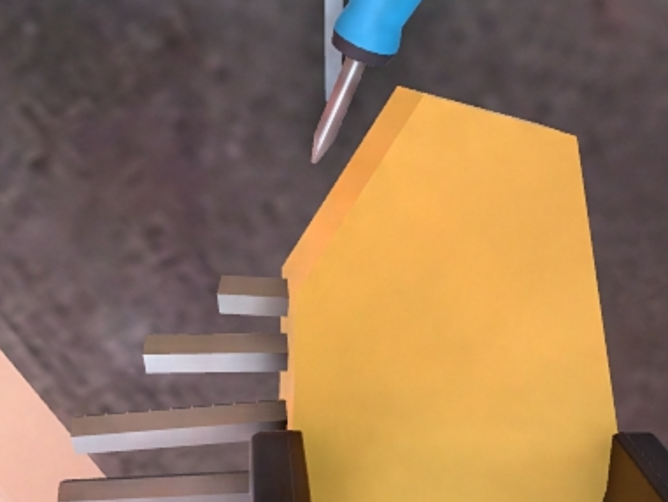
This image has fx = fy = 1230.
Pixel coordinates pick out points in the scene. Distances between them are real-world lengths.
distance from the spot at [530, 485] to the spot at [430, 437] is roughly 1.5 cm
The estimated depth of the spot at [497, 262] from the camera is 15.7 cm.
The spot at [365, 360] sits 15.9 cm from the camera.
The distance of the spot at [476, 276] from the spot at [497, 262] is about 0.3 cm.
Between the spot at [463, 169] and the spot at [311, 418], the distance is 3.8 cm.
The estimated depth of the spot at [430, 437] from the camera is 16.2 cm.
